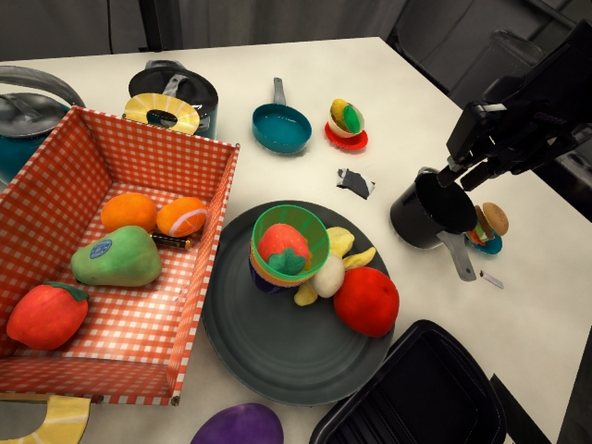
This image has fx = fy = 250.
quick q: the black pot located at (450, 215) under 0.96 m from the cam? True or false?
true

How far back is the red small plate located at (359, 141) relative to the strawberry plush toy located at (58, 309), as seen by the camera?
roughly 0.321 m

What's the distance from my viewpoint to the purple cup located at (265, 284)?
roughly 0.260 m

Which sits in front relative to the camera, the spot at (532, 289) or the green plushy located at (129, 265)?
the green plushy located at (129, 265)

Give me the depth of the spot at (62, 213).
roughly 0.263 m

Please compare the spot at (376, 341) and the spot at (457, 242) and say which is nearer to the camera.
the spot at (376, 341)

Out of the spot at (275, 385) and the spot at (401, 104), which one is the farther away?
the spot at (401, 104)

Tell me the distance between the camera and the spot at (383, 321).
roughly 0.282 m

